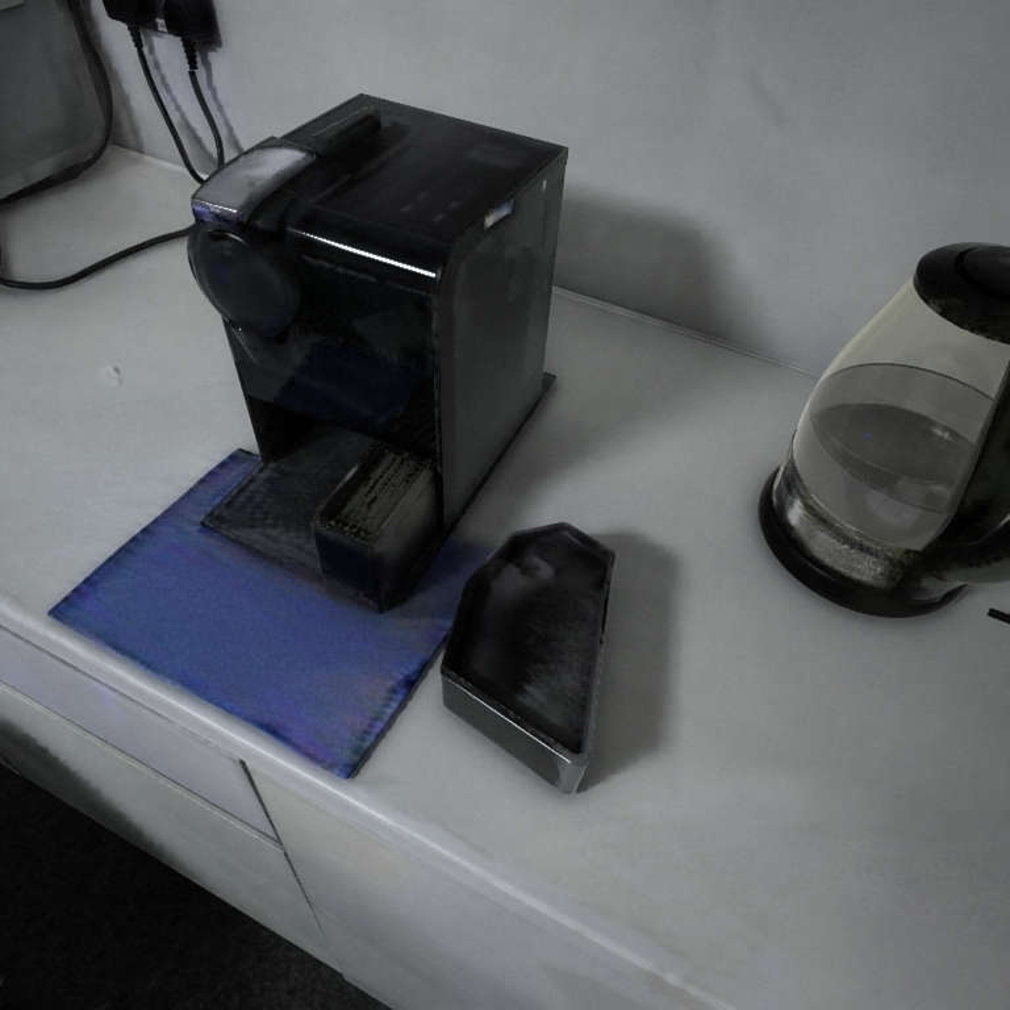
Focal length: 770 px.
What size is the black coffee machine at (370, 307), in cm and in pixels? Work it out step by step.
True span ≈ 36.8 cm
Endpoints: (355, 604), (382, 98)
Span in the image = √((382 − 355)² + (604 − 98)²) = 507 px
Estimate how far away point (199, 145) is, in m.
0.947
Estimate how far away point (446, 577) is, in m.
0.577
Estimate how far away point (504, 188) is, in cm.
49.5
